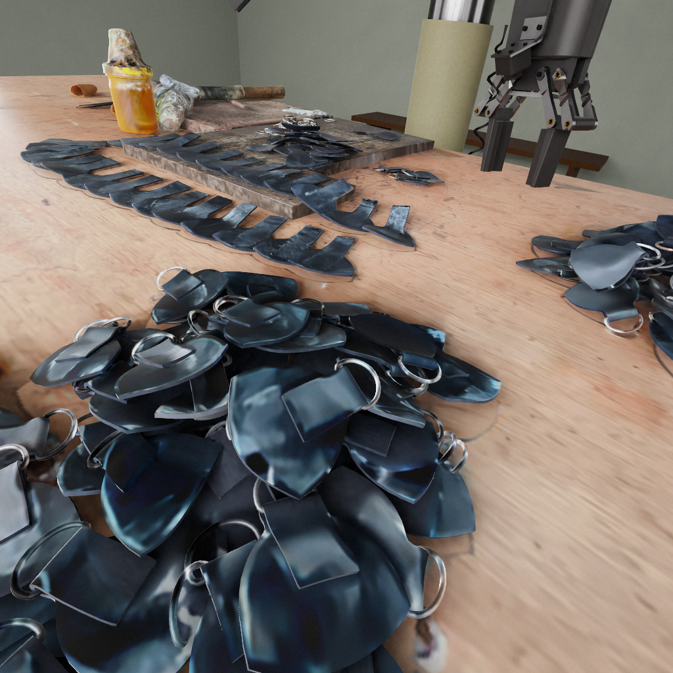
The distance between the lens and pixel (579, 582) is 6.0 inches.
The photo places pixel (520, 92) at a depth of 16.7 inches.
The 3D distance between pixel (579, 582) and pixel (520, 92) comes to 17.8 inches.
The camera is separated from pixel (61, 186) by 17.4 inches.
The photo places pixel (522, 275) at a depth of 14.0 inches.
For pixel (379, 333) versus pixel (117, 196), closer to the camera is pixel (379, 333).
